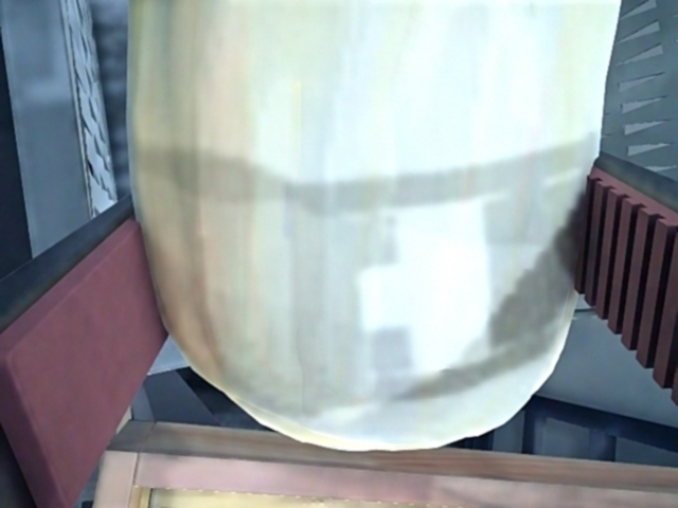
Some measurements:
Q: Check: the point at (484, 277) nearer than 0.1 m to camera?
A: Yes
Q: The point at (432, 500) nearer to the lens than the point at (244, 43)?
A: No
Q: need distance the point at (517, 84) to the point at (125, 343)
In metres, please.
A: 0.061 m
